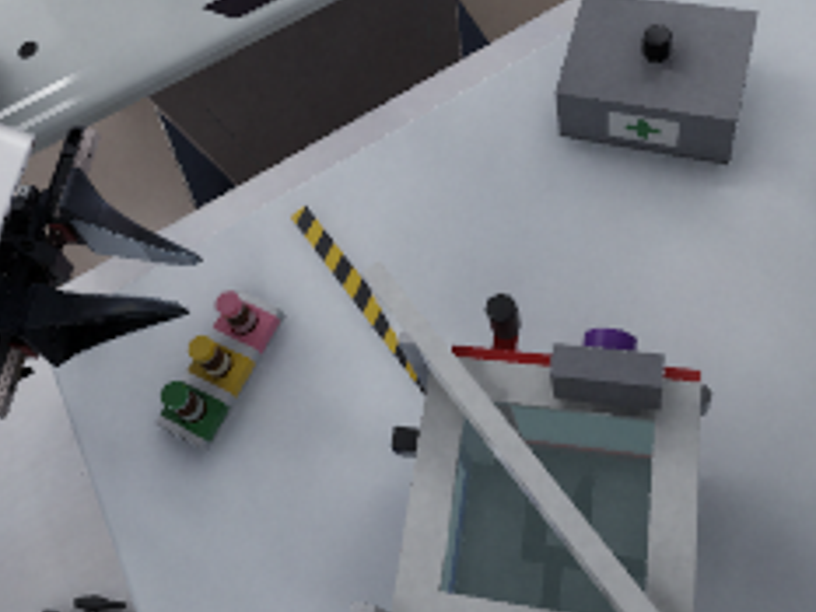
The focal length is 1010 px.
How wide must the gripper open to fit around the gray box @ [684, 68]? Just about 11.3 cm.
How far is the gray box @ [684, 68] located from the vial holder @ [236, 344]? approx 33.6 cm
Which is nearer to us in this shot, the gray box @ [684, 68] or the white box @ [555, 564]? That would be the white box.
